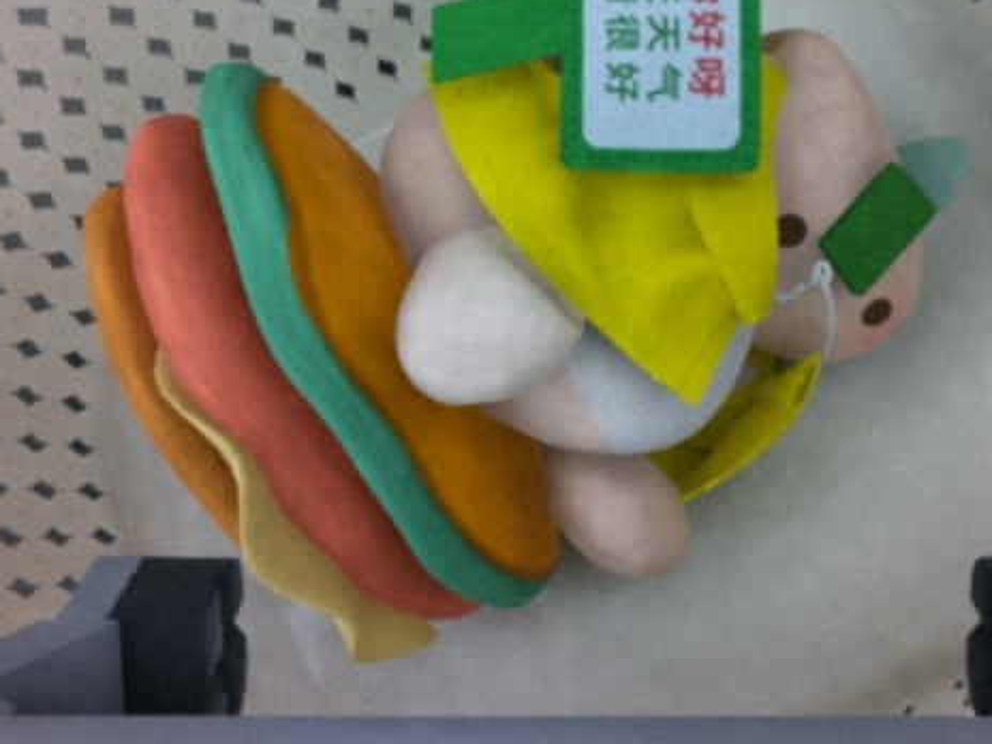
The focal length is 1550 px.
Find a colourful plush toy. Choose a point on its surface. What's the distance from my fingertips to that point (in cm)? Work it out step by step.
Where the fingertips would meet: at (606, 612), depth ≈ 16.9 cm
Colourful plush toy: at (338, 306), depth ≈ 26.2 cm
Forward = object depth - fingertip depth = 26.2 - 16.9 = 9.3 cm
Right of the fingertips ≈ -4.3 cm
Down from the fingertips ≈ -2.9 cm
Distance = √(forward² + right² + down²) = √(9.3² + (-4.3)² + (-2.9)²) = 10.6 cm
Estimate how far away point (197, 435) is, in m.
0.272
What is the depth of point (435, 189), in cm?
28.9
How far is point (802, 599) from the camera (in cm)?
35.4
